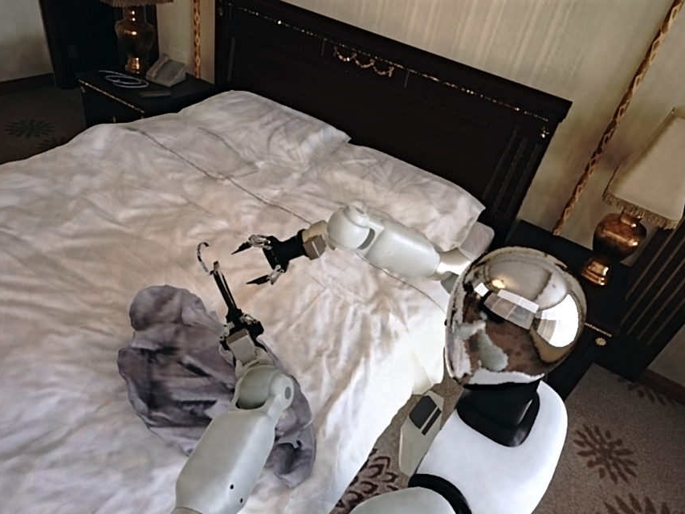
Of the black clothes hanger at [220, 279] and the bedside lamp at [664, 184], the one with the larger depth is the bedside lamp.
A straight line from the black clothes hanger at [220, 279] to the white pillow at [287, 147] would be 1.4 meters long.
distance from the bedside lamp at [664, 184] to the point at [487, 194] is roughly 0.8 meters
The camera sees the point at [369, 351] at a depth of 1.5 meters.
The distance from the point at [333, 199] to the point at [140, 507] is 1.4 meters.
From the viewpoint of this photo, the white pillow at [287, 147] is 2.4 meters away.
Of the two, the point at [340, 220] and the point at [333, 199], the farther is the point at [333, 199].
